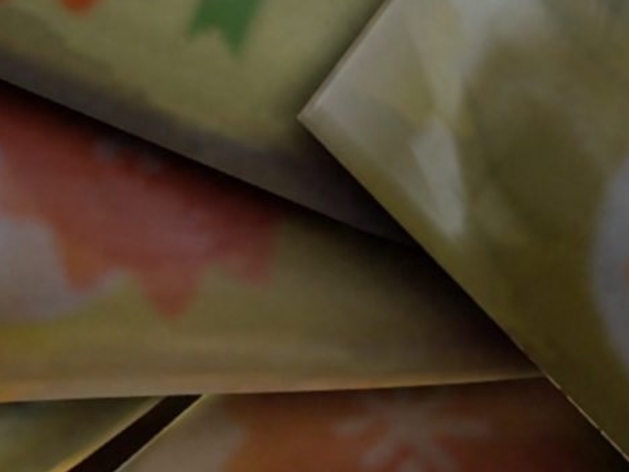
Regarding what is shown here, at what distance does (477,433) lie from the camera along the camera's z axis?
59.7 cm

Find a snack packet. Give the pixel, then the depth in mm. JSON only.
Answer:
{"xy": [507, 151], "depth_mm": 575}

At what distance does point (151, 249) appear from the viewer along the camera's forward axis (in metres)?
0.583

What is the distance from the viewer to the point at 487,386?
600mm

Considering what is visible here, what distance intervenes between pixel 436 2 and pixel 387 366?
34 millimetres

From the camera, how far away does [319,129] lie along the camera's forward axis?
0.567 meters

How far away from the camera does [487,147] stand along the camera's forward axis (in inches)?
22.64

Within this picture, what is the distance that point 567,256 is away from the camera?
0.572 meters

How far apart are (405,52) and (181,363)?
0.034m

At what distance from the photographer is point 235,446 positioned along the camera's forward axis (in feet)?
1.955

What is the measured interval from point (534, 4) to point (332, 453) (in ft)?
0.147

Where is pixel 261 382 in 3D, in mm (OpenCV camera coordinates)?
(-4, 12, 587)

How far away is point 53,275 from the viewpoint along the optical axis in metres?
0.582

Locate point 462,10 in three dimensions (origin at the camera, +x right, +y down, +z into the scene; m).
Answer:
(0.012, -0.019, 0.575)
